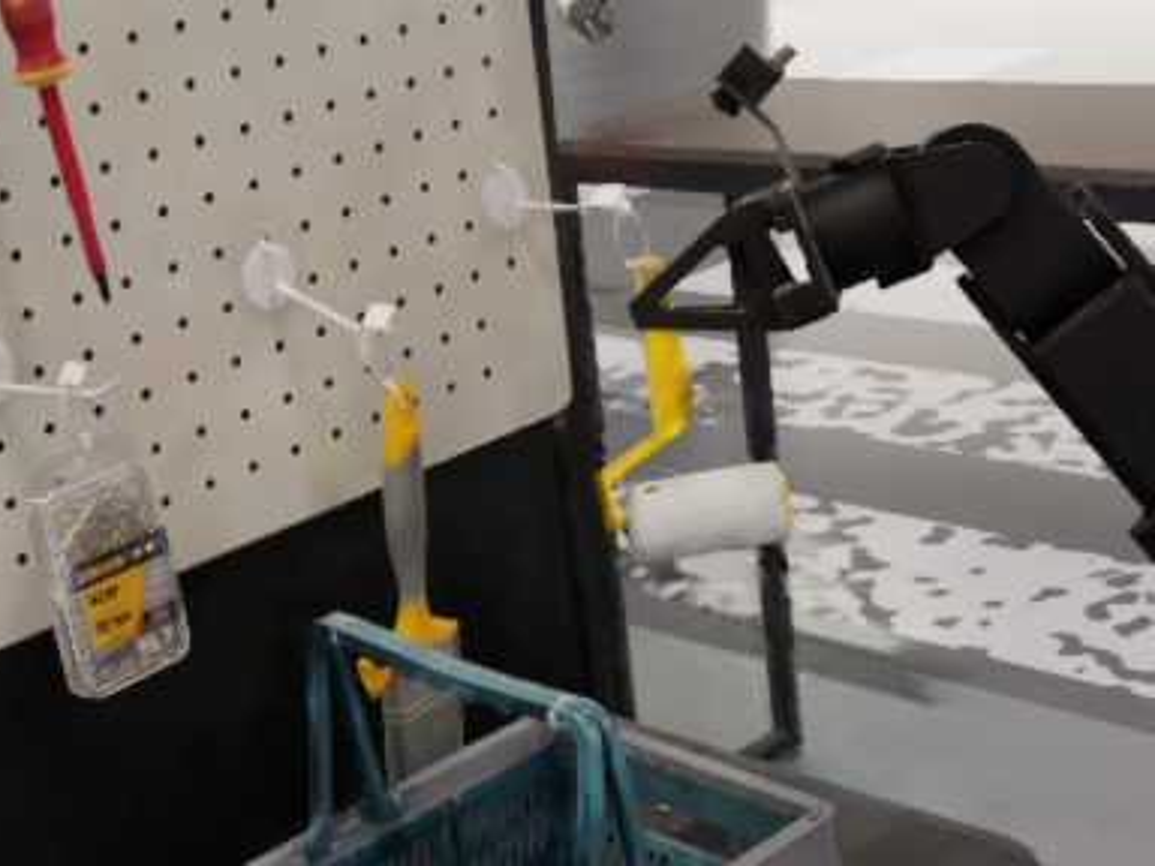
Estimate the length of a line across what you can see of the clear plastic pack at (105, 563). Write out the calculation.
Actual size ≈ 14.0 cm
Edge pixels: (63, 394), (135, 681)
Apparent size = √((135 - 63)² + (681 - 394)²) = 296 px
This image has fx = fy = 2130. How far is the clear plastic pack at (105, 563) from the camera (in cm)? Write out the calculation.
Distance = focal length · actual size / apparent size = 2130 · 14.0 / 296 = 100.7 cm
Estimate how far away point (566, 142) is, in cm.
245.2
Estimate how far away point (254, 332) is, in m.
1.109
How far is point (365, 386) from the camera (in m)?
1.165
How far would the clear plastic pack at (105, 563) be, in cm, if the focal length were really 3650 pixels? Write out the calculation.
Distance = focal length · actual size / apparent size = 3650 · 14.0 / 296 = 172.6 cm
